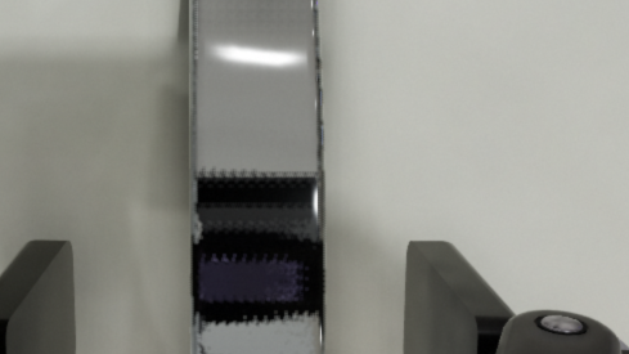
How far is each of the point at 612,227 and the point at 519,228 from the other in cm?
1.8

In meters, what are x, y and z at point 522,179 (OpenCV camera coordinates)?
(0.039, 0.000, 0.177)

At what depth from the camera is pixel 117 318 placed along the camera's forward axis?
17.4cm

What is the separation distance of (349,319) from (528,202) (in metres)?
0.04

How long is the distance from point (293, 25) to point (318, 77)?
1.0 centimetres

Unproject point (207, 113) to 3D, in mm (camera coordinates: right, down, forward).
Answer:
(-17, -10, 144)

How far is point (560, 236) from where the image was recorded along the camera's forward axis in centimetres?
18.0

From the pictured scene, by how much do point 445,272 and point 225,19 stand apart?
0.185ft

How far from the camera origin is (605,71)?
0.572ft

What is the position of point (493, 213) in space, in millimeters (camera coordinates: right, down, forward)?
(34, 7, 177)

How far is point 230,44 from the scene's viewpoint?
5.84 inches

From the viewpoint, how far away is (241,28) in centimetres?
15.0

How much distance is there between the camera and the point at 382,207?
175mm

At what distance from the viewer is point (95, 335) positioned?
0.17 metres

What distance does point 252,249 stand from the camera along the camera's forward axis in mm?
143

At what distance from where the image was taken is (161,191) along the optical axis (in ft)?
0.56

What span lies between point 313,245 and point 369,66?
4.2 centimetres
